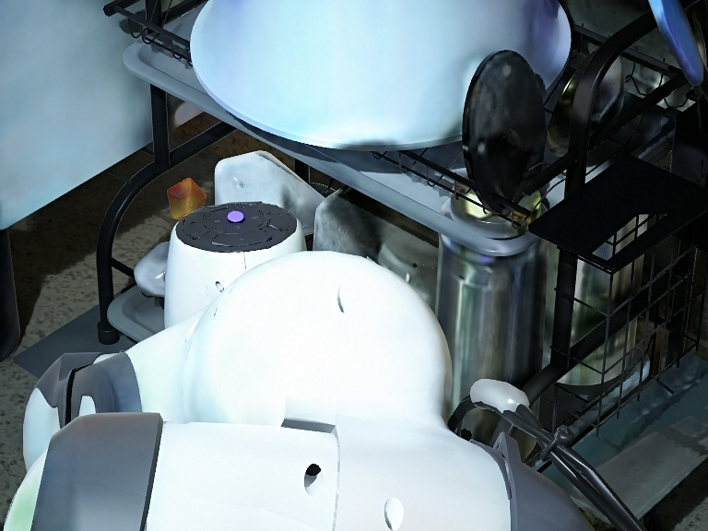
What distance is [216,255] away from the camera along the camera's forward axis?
114.8cm

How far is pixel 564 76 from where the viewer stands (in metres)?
1.561

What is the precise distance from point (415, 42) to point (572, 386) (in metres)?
0.370

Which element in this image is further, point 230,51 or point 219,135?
point 219,135

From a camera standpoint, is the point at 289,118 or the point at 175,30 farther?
the point at 175,30

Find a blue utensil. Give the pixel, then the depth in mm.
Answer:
(675, 21), 1281 mm

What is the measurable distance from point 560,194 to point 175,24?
35.0 cm

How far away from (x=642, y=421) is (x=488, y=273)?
0.753 ft

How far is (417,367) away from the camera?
0.798 meters

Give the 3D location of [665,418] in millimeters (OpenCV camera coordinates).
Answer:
(234, 115, 1576)

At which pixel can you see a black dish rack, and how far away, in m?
(619, 159), 1.426 m

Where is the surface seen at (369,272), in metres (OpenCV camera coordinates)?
(0.006, 0.003, 0.808)

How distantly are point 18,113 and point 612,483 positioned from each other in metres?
0.520

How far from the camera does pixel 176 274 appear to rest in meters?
1.171

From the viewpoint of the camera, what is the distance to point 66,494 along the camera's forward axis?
2.340 feet

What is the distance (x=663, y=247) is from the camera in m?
1.628

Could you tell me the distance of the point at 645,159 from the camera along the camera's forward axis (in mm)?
1466

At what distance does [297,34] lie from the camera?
1408 mm

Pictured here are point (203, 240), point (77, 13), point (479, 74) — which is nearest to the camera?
point (203, 240)

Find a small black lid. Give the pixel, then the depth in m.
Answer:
[495, 147], 1.386 m
